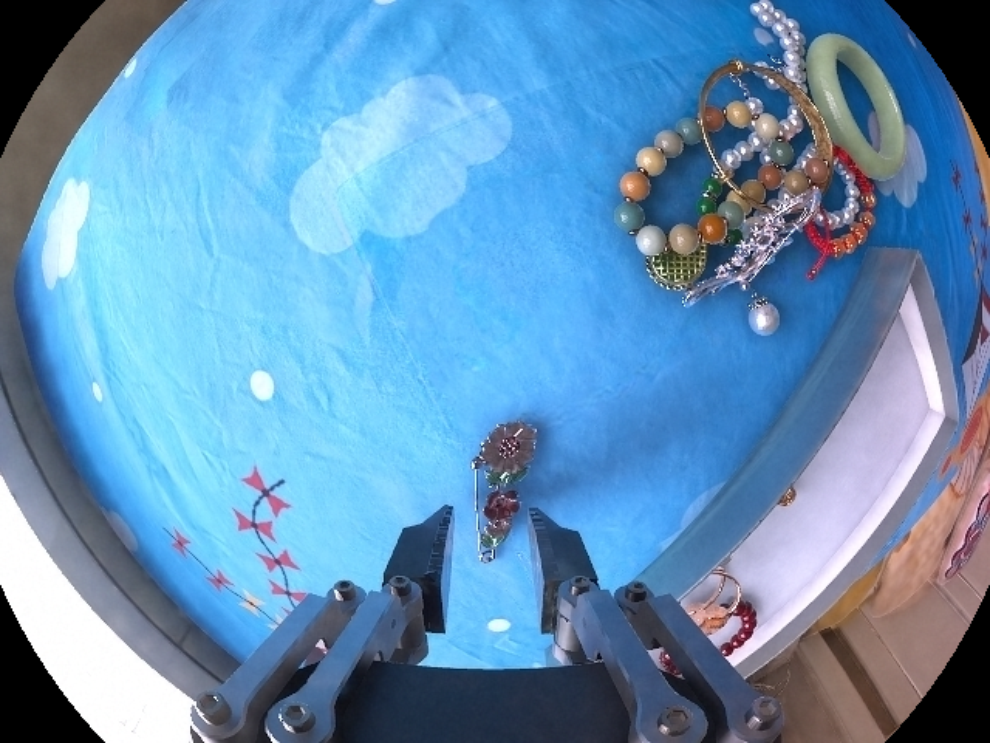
- TCP correction for the shallow tray box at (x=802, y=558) (inches; count right and down as positive): [8.4, 2.9]
- jaw alignment to the spot at (x=372, y=483) (inches; use signs: + is right and down): [-2.0, -0.3]
- the shallow tray box offset from the jaw tips along pointing direction (inches): 0.8
- gripper advance to level with the spot at (x=136, y=542) (inches): 0.9
- the spot at (x=136, y=542) horizontal side vs hand: left
- gripper aim correction toward the spot at (x=600, y=568) (inches; use signs: + is right and down): [2.2, 1.8]
- Own-frame vertical fingertip shift toward the spot at (x=136, y=542): down
